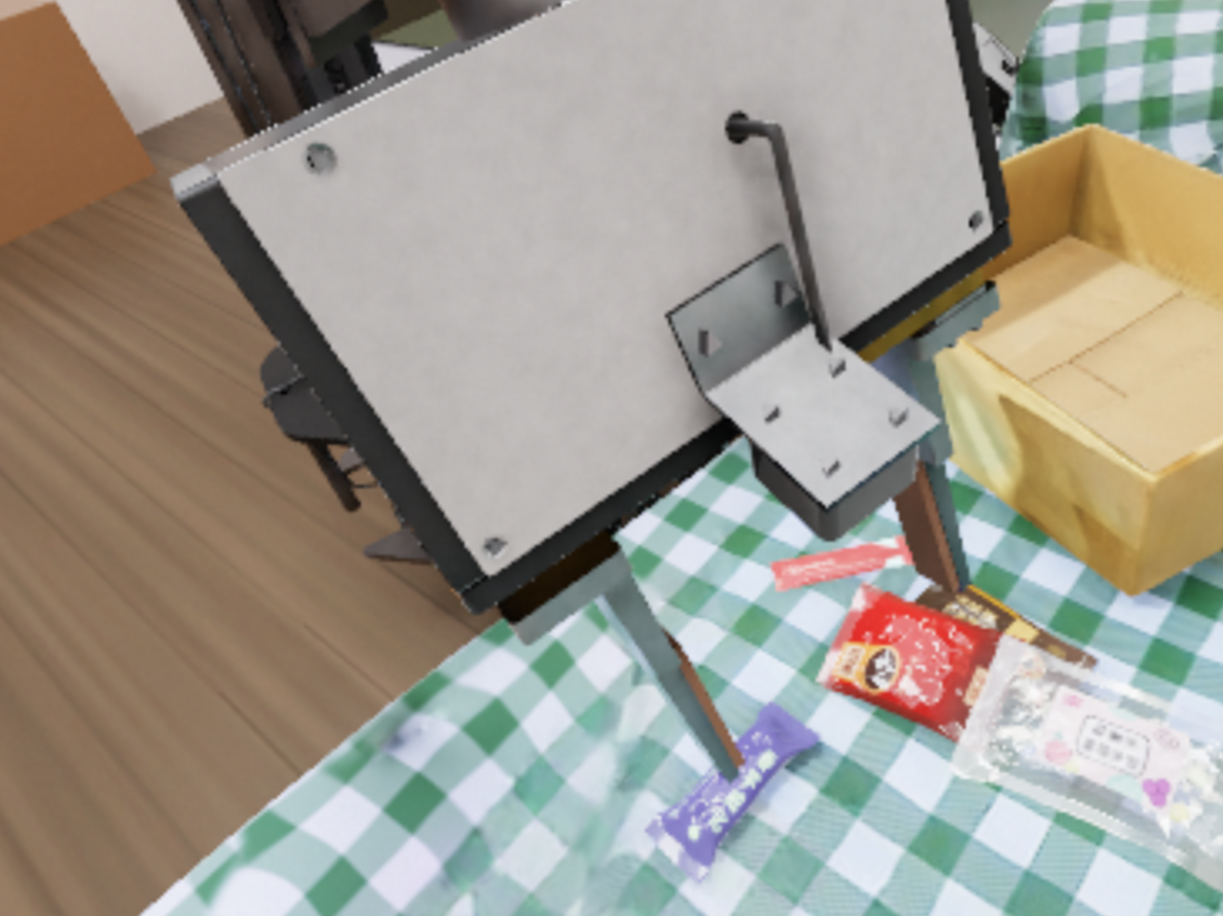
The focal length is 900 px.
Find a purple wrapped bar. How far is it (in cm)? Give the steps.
Position in the image: (776, 733)
Opposite edges: (671, 855), (788, 714)
Apparent size = √((788 - 671)² + (855 - 714)²) = 183 px
Physical size ≈ 10.5 cm
Depth = focal length · physical size / apparent size = 900 · 10.5 / 183 = 51.6 cm
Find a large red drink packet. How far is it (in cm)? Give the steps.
Position in the image: (920, 687)
Opposite edges: (839, 628), (982, 688)
Apparent size = √((982 - 839)² + (688 - 628)²) = 155 px
Physical size ≈ 9.3 cm
Depth = focal length · physical size / apparent size = 900 · 9.3 / 155 = 54.0 cm
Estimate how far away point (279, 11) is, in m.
0.819
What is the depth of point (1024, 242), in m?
0.793
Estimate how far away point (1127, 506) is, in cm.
51.4
